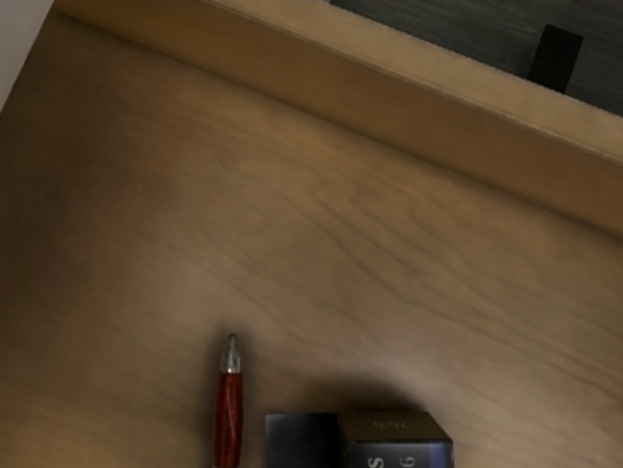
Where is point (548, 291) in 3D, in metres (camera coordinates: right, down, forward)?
(0.104, 0.023, 0.237)

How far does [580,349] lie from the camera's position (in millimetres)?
238

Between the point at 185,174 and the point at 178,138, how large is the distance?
17mm

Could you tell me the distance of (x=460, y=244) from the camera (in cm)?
23.4

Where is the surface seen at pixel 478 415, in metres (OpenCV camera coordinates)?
(0.071, 0.076, 0.235)

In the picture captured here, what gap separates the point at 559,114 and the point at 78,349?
0.690ft

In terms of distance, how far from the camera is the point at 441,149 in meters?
0.208

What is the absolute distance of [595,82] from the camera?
97.9 cm

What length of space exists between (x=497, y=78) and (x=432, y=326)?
0.120 metres

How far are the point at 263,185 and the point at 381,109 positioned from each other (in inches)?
2.69

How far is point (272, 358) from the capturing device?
0.228 meters

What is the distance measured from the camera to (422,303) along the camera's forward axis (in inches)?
9.17

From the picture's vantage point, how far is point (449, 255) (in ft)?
0.766

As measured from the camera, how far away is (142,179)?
22.3 cm

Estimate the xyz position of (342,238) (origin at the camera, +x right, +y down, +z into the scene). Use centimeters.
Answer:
(1.3, 0.0, 23.0)

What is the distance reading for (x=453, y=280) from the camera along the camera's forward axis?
234mm

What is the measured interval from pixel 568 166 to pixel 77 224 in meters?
0.200
